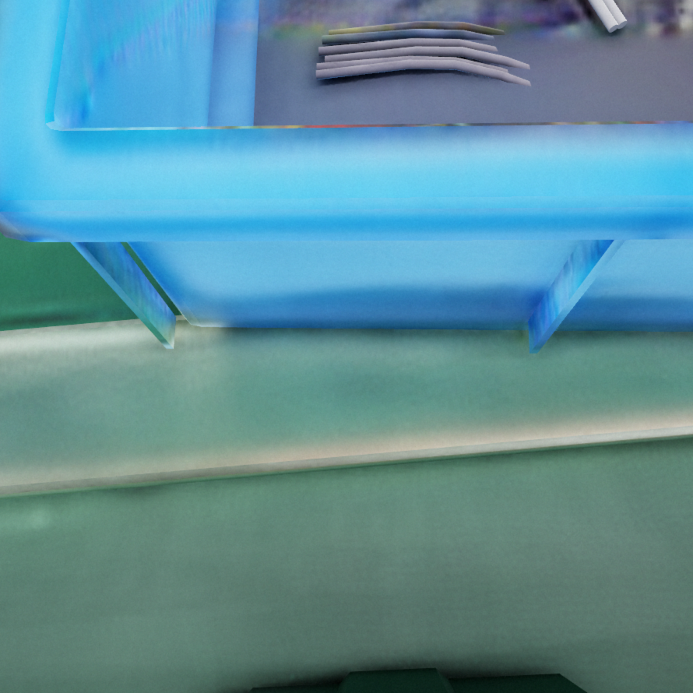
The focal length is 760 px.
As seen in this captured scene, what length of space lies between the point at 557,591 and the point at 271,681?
0.269ft

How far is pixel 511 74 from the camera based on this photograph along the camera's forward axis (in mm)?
220

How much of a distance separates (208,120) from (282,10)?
4.3cm

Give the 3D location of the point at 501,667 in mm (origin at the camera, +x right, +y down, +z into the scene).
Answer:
(42, 86, 204)

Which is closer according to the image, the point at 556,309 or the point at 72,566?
the point at 556,309

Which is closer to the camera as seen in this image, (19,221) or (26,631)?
(19,221)

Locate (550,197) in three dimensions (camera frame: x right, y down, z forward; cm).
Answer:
(3.1, -2.2, 11.4)

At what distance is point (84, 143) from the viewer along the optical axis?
0.120 m

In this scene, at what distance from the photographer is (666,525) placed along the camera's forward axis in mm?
211

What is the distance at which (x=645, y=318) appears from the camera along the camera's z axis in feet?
0.662

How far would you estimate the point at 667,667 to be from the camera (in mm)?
202

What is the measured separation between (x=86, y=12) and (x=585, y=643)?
0.191 m

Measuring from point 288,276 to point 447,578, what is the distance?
96 mm

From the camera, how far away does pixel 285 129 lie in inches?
4.69

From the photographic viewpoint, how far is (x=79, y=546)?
21.7 cm

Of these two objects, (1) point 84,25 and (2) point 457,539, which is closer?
(1) point 84,25

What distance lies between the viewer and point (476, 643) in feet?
0.674
